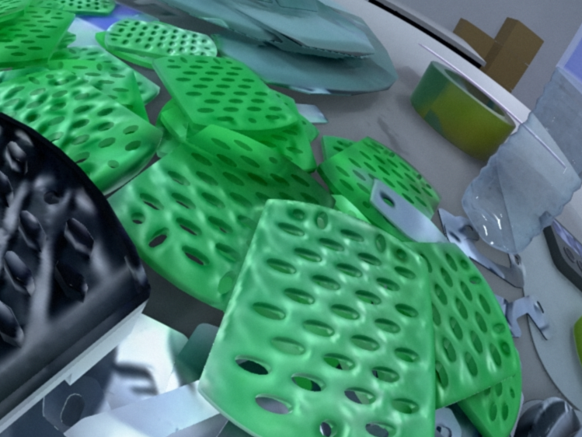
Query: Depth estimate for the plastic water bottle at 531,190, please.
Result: 0.16 m
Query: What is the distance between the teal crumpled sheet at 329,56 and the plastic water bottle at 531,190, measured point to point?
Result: 0.20 m
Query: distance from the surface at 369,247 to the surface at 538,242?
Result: 0.23 m
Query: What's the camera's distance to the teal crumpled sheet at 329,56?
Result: 0.28 m
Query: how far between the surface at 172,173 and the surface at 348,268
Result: 0.06 m
